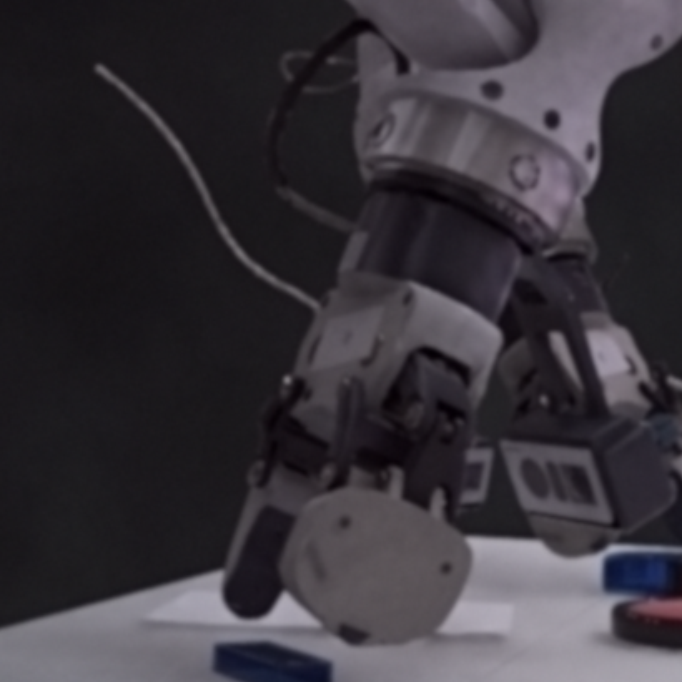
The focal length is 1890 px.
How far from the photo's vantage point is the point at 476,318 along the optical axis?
24.55 inches

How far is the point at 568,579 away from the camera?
3.168 feet

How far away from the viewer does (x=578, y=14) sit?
0.627 meters

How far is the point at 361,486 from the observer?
601 millimetres

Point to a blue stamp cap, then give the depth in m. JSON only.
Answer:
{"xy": [305, 677], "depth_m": 0.609}

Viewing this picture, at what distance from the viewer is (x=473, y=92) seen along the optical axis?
24.75 inches

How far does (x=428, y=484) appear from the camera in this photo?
0.599 meters

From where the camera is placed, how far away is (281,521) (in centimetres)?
66.8

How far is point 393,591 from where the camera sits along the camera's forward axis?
0.599 metres
